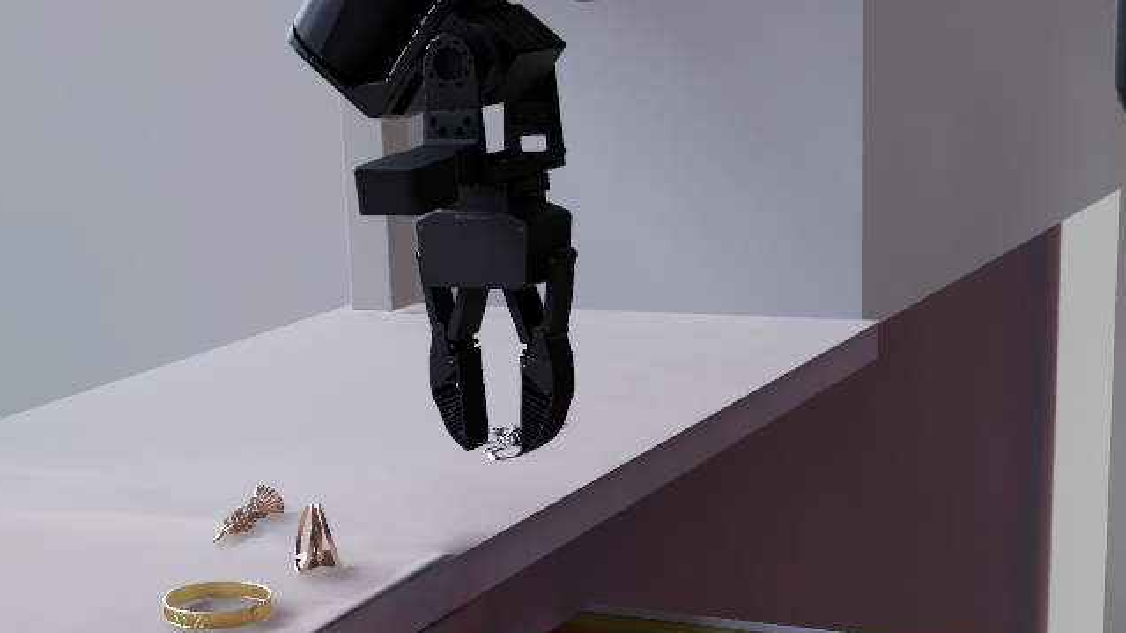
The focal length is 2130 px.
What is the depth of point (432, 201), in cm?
120.7
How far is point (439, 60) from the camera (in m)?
1.259
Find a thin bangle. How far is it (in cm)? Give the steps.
Location: (175, 595)
Edges: (164, 610), (271, 600)
Apparent size = sqrt((271 - 164)^2 + (610 - 600)^2) = 107 px
Real size ≈ 6.0 cm
Distance = focal length * real size / apparent size = 2130 * 6.0 / 107 = 119.4 cm
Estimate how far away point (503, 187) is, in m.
1.281
